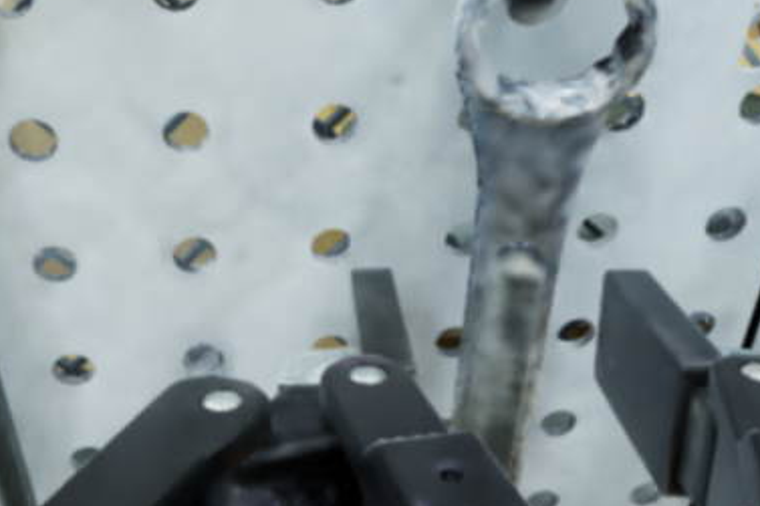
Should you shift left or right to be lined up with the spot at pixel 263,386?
Left
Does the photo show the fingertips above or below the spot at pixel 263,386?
Above
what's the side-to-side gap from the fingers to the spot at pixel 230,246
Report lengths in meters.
0.047m left
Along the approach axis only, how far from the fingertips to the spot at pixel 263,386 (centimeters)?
Approximately 1.9cm
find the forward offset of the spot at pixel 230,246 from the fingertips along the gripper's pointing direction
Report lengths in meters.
Approximately 0.010m
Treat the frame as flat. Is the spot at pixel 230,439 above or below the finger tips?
Below
